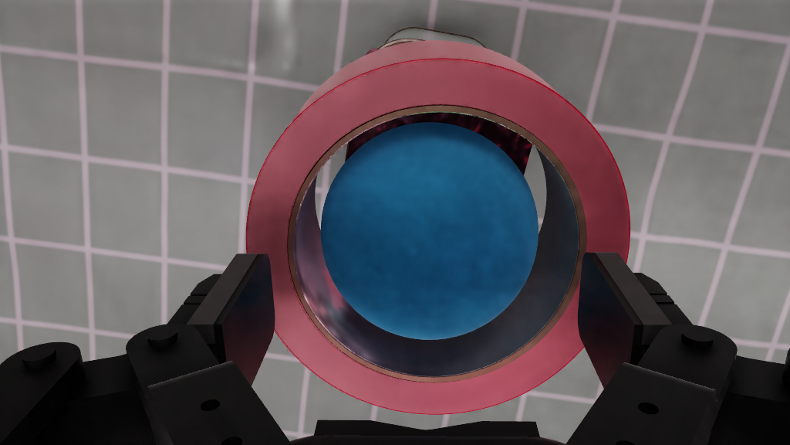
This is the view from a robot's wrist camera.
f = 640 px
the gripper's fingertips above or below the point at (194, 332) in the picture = above
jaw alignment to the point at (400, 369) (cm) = 1 to the left; 3 down
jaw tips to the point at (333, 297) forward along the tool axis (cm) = 3
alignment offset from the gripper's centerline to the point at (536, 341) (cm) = 3 to the right; 2 down
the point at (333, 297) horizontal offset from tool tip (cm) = 3 to the left
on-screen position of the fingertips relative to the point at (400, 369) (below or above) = above
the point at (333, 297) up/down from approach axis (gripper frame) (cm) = 2 down
